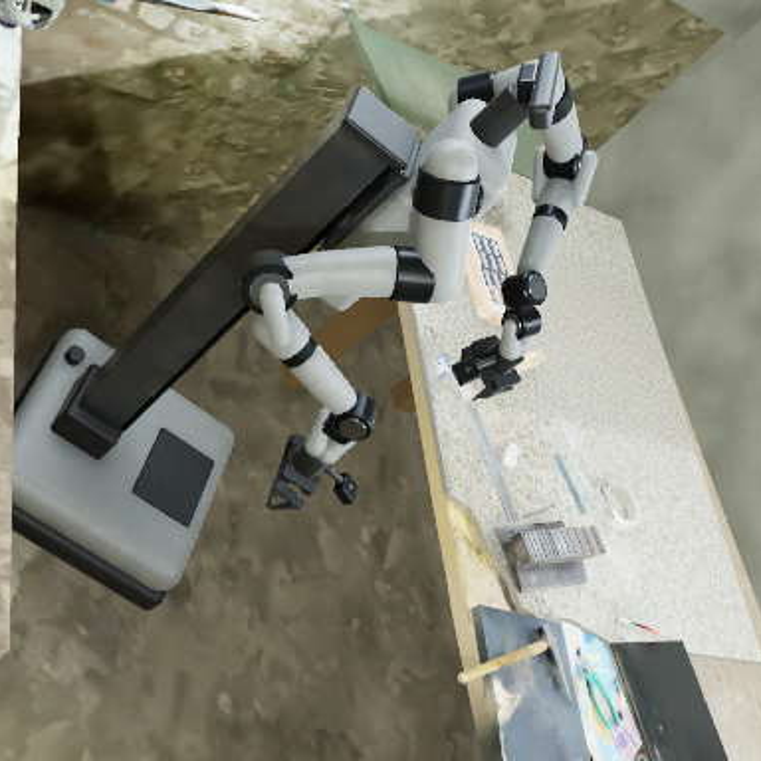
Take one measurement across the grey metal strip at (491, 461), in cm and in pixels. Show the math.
True size ≈ 23.5 cm
Edges: (471, 406), (513, 520)
Size in pixels = sqrt((513 - 471)^2 + (520 - 406)^2) = 121 px
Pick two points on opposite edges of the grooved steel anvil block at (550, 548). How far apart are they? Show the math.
True size ≈ 12.7 cm
Edges: (547, 523), (556, 588)
Size in pixels = sqrt((556 - 547)^2 + (588 - 523)^2) = 66 px
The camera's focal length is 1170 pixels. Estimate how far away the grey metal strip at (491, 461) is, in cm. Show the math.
Depth = focal length * true size / size in pixels = 1170 * 23.5 / 121 = 227.2 cm
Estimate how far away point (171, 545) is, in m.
2.504
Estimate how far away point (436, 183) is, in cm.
171.8
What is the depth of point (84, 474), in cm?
245.9
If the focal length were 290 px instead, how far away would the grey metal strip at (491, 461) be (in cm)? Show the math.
Depth = focal length * true size / size in pixels = 290 * 23.5 / 121 = 56.3 cm
